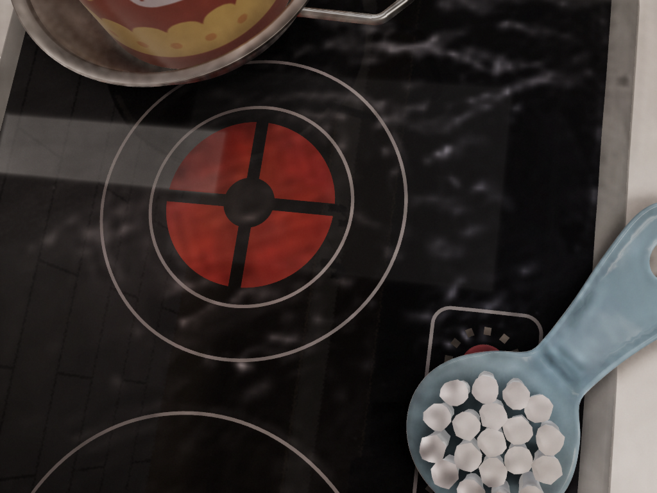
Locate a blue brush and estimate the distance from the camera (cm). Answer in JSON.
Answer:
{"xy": [469, 445], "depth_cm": 16.8}

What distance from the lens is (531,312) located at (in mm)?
196

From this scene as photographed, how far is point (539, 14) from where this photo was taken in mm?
215

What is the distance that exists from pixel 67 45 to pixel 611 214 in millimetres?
157

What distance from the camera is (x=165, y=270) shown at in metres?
0.215

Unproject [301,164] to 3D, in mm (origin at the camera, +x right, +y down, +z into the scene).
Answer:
(-8, -24, 216)

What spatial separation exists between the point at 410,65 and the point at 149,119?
81 mm

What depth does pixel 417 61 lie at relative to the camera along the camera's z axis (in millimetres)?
218

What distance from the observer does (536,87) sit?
0.689ft

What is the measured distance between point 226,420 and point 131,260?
0.180ft

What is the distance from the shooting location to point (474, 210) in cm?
20.5

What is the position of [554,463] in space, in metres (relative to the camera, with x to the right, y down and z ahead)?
(0.049, 0.047, 0.162)

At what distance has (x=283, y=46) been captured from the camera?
8.89 inches

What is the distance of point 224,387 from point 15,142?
0.104 meters

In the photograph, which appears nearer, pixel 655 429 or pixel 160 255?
pixel 655 429

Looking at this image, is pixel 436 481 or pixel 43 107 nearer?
pixel 436 481

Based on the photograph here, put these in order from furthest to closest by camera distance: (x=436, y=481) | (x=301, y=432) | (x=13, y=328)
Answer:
(x=13, y=328) > (x=301, y=432) > (x=436, y=481)

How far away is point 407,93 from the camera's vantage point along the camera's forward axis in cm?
21.6
